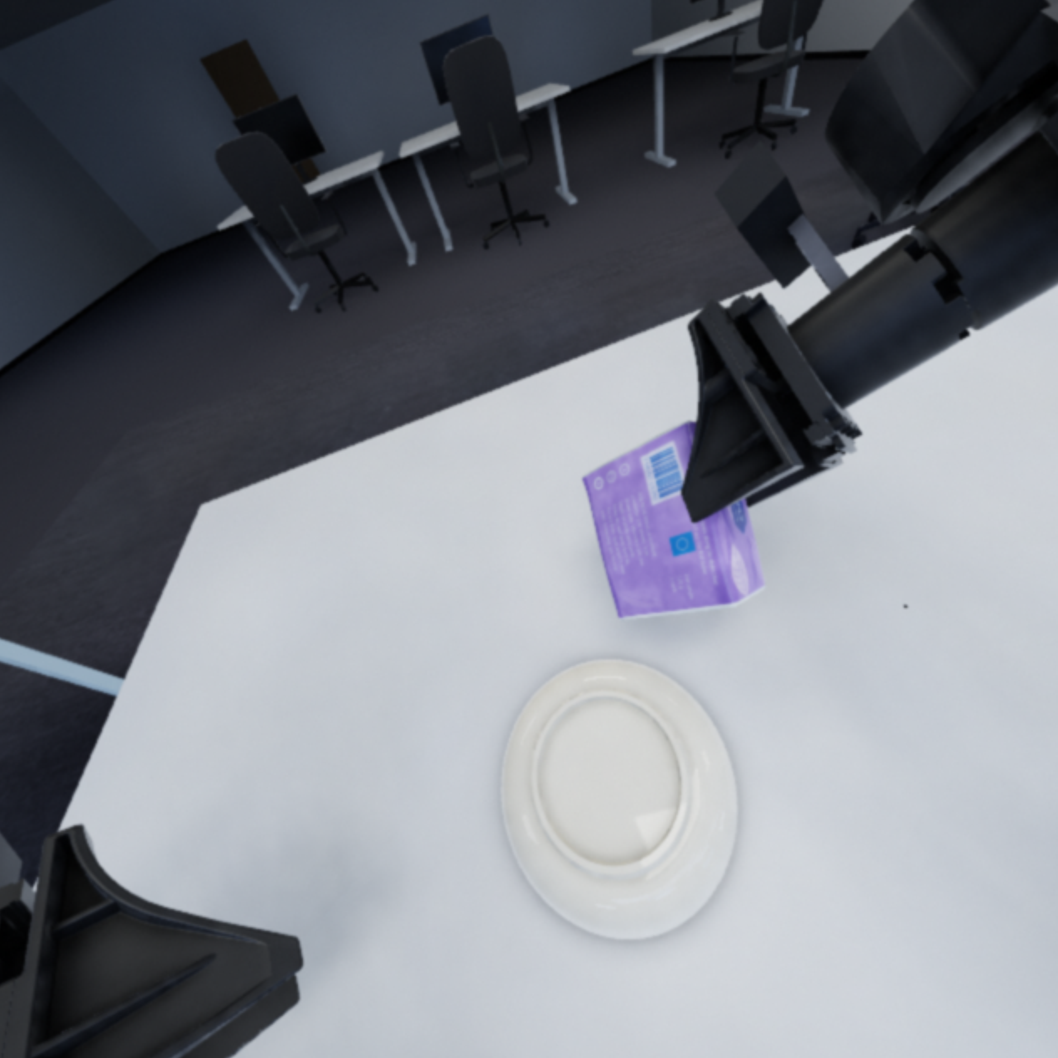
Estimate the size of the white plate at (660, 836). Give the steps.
True size ≈ 16.7 cm
Opposite edges: (502, 799), (736, 799)
Size in pixels = 736 - 502 = 234 px
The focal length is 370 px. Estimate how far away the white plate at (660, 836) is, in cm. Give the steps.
Depth = focal length · true size / size in pixels = 370 · 16.7 / 234 = 26.4 cm
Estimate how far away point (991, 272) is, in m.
0.150
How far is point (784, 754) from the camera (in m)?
0.279
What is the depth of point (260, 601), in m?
0.497
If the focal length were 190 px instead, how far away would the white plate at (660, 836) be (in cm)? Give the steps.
Depth = focal length · true size / size in pixels = 190 · 16.7 / 234 = 13.6 cm
